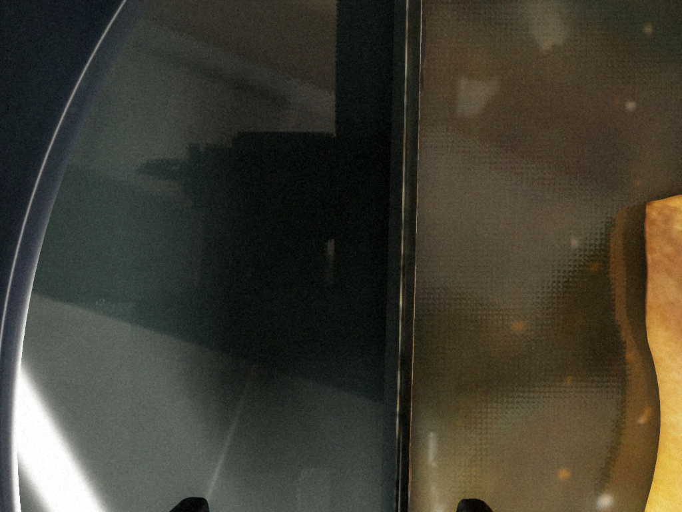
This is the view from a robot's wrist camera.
Q: How far is point (543, 488) from where the picture was taken?
A: 122 mm.
Q: How far is point (504, 255) from where the picture was taken?
A: 116 mm.
Q: How far is point (105, 231) from where the picture was taken?
A: 114 mm.
Q: How far is point (455, 278) from where the picture was taken?
A: 116 mm.
Q: How far is point (473, 73) from where the picture was taken?
A: 112 mm.
Q: How far is point (530, 325) from where the picture was taken?
A: 118 mm.
